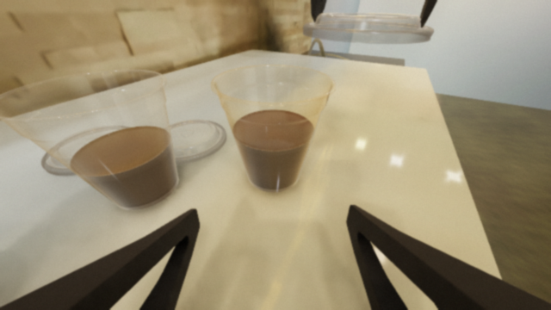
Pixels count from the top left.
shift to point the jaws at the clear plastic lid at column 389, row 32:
Right: 6.9cm and up: 9.7cm.
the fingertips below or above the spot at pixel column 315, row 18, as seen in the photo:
Below.
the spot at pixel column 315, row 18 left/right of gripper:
Right.
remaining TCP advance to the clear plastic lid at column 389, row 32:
4.8cm.
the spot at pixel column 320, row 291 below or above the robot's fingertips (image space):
Below.
